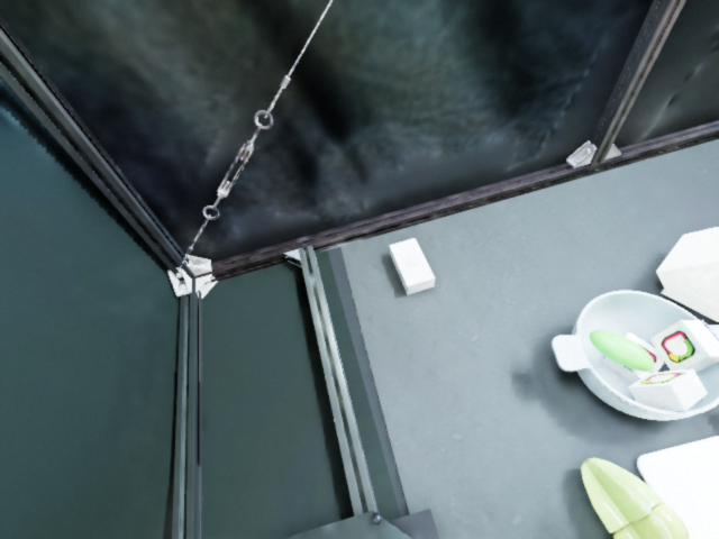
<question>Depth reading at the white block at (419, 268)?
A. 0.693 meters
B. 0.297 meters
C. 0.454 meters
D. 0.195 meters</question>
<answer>C.</answer>
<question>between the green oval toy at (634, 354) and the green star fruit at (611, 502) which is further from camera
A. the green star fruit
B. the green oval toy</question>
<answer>B.</answer>
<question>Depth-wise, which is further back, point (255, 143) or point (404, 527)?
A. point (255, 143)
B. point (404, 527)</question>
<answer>A.</answer>
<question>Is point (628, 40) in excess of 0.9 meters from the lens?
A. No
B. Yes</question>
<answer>A.</answer>
